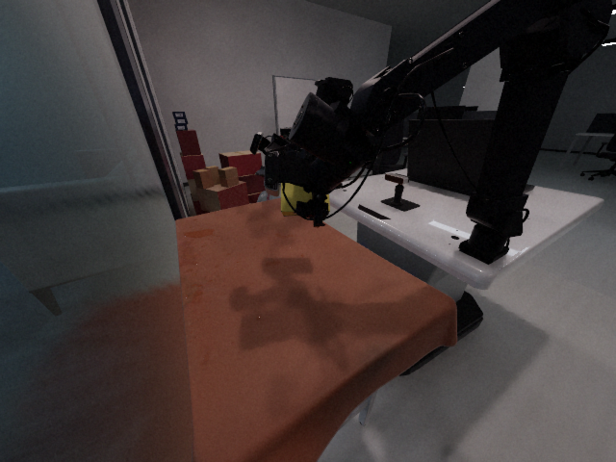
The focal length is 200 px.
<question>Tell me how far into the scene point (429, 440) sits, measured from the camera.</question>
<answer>From the lens, point (429, 440) is about 28.8 inches away.</answer>
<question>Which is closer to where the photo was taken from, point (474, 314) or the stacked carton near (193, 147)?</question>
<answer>Of point (474, 314) and the stacked carton near (193, 147), nearest the camera position is point (474, 314).</answer>
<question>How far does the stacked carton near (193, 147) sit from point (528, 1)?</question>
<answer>Going straight from point (528, 1) to the stacked carton near (193, 147) covers 87.2 inches.</answer>
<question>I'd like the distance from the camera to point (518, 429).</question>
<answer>Relative to the camera, point (518, 429) sits at a depth of 29.8 inches.</answer>
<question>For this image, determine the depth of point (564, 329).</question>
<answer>Point (564, 329) sits 43.8 inches from the camera.</answer>
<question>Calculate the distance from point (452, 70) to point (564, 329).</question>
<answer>The segment joining point (452, 70) and point (564, 329) has a length of 65.4 inches.</answer>
